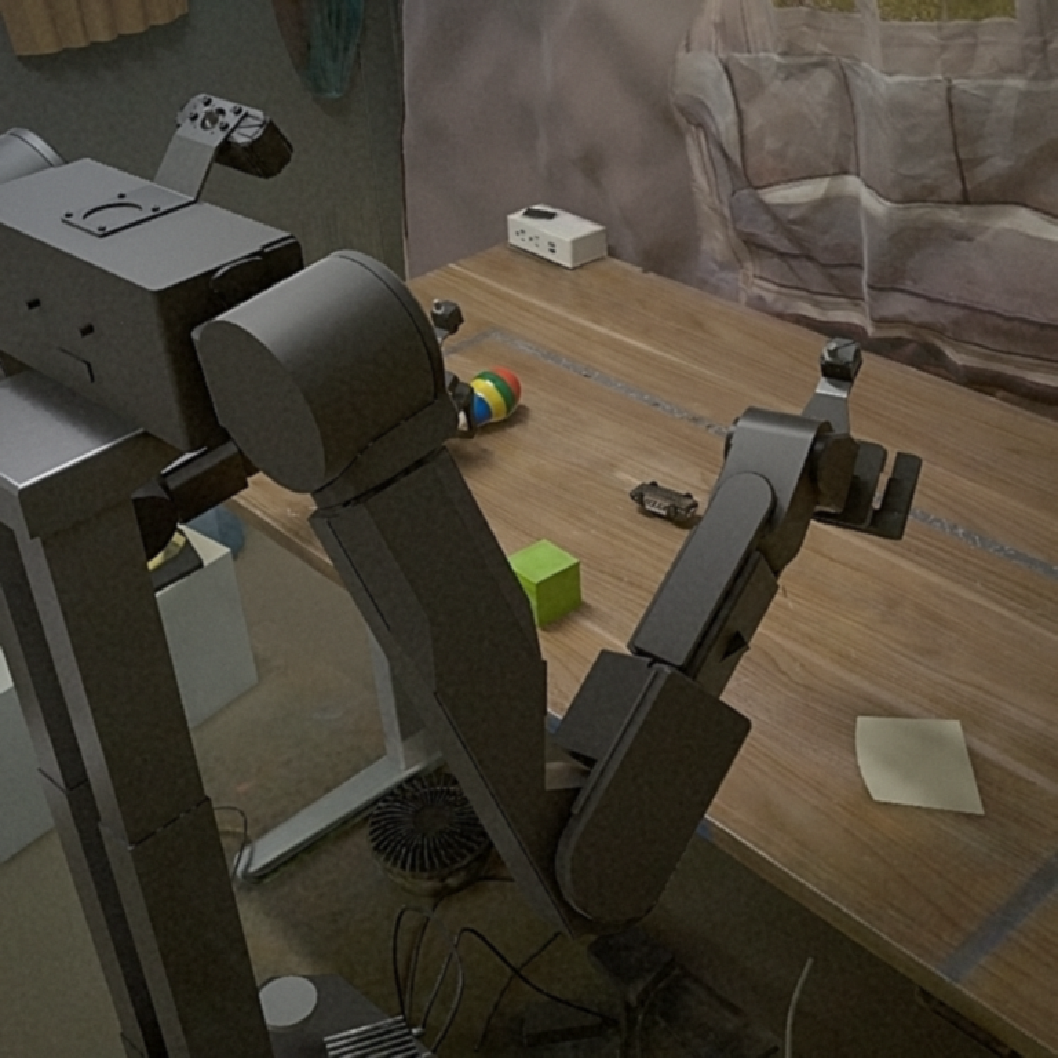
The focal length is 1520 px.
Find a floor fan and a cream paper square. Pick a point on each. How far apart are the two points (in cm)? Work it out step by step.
Floor fan: pixel (438, 846), depth ≈ 231.1 cm
Cream paper square: pixel (903, 774), depth ≈ 124.9 cm
Gap across the image ≈ 52.6 cm
Depth gap = 231.1 - 124.9 = 106.2 cm
Total distance = √(gap across the image² + depth gap²) = √(52.6² + 106.2²) = 118.5 cm
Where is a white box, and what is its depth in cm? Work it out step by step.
Position in the image: (528, 236)
Edge pixels: (507, 217), (605, 255)
Apparent size = √((605 - 507)² + (255 - 217)²) = 105 px
Actual size ≈ 15.9 cm
Depth = focal length · actual size / apparent size = 1520 · 15.9 / 105 = 230.2 cm
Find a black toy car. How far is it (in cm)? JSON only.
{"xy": [677, 504], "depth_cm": 157.5}
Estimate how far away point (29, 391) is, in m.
1.084
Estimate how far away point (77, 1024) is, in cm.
218.2
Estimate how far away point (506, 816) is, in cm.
97.2
